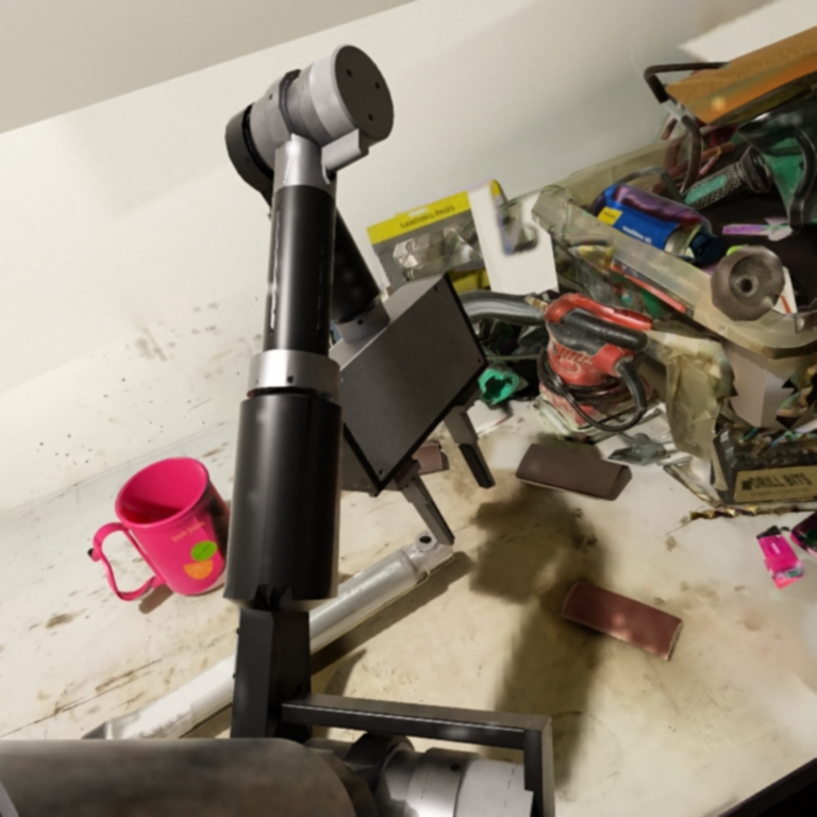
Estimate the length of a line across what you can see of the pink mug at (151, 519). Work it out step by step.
Actual size ~ 13.6 cm
Opposite edges: (128, 479), (193, 594)
Size in the image = sqrt((193 - 128)**2 + (594 - 479)**2) = 132 px
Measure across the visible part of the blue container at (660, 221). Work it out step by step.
Actual size ~ 5.6 cm
Opposite edges: (650, 244), (671, 200)
Size in the image = sqrt((671 - 650)**2 + (244 - 200)**2) = 49 px
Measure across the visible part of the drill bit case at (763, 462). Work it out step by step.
Actual size ~ 6.9 cm
Opposite edges: (763, 427), (763, 503)
Size in the image = 503 - 427 = 76 px
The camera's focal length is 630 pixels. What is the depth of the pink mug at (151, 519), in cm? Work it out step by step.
Depth = focal length * actual size / size in the image = 630 * 13.6 / 132 = 64.9 cm
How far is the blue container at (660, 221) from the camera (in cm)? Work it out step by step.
Depth = focal length * actual size / size in the image = 630 * 5.6 / 49 = 72.0 cm
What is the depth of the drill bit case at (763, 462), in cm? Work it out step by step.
Depth = focal length * actual size / size in the image = 630 * 6.9 / 76 = 57.2 cm
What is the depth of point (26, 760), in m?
0.11
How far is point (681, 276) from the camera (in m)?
0.62
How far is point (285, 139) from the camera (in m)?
0.34
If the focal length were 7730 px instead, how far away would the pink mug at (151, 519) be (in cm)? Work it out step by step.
Depth = focal length * actual size / size in the image = 7730 * 13.6 / 132 = 796.4 cm
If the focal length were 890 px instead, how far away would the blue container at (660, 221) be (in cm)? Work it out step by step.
Depth = focal length * actual size / size in the image = 890 * 5.6 / 49 = 101.7 cm
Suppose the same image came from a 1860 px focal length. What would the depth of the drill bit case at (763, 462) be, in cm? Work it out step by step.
Depth = focal length * actual size / size in the image = 1860 * 6.9 / 76 = 168.9 cm
